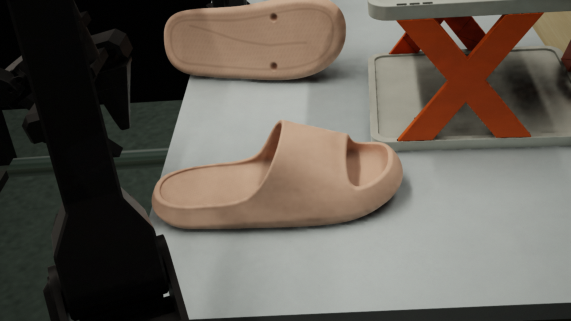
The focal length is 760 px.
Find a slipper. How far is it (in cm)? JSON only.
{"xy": [333, 192], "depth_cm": 74.3}
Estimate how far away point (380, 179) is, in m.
0.753
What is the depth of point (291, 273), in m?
0.700
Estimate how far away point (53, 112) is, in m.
0.482
